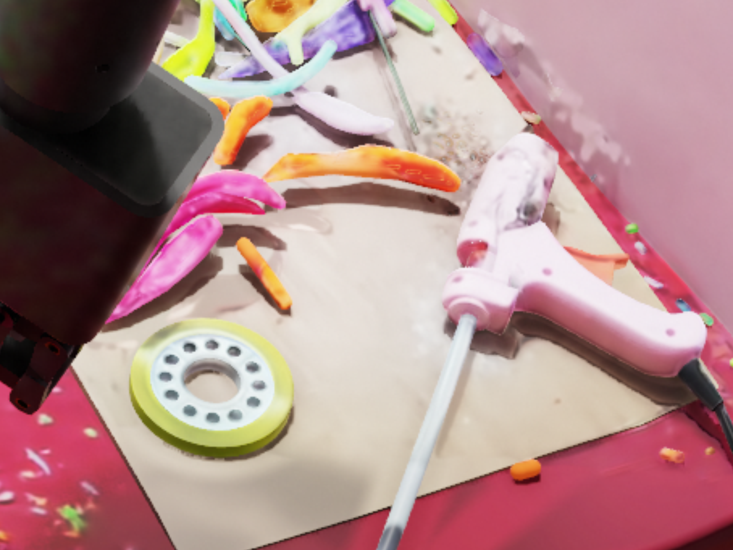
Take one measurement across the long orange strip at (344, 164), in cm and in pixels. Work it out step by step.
True size ≈ 7.8 cm
Endpoints: (277, 161), (451, 170)
Apparent size = √((451 - 277)² + (170 - 161)²) = 174 px
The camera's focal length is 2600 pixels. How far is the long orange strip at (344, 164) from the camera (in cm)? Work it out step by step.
Depth = focal length × true size / apparent size = 2600 × 7.8 / 174 = 116.6 cm
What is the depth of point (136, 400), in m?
1.034
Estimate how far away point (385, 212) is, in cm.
113.2
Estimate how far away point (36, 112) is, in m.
0.695
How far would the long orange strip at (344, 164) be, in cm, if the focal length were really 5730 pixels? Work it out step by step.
Depth = focal length × true size / apparent size = 5730 × 7.8 / 174 = 256.9 cm
